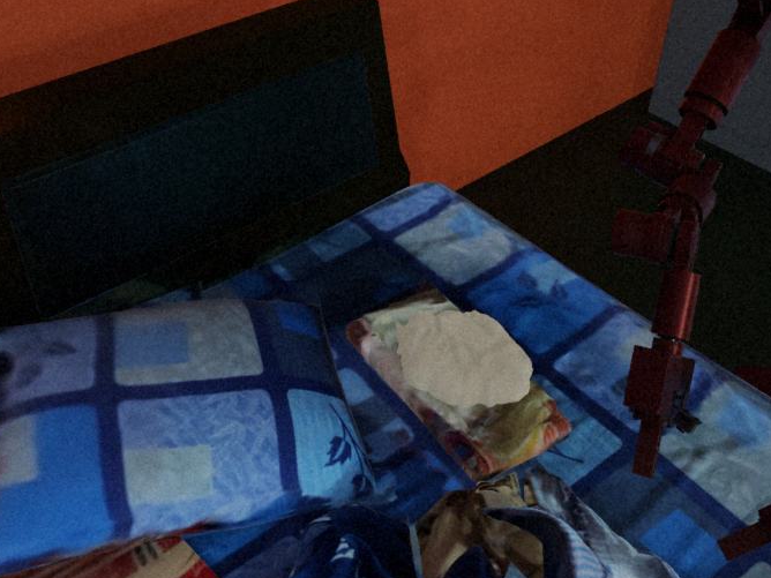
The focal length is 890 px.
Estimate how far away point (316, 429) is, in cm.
130.0
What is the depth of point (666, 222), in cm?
113.7
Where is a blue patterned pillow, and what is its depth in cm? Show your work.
Location: (215, 456)
Endpoints: (119, 311), (165, 537)
Apparent size = √((165 - 119)² + (537 - 311)²) = 231 px
Physical size ≈ 32.7 cm
Depth = focal length × physical size / apparent size = 890 × 32.7 / 231 = 126.0 cm
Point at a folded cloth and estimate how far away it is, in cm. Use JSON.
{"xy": [464, 447], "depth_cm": 129.5}
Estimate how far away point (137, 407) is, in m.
1.207
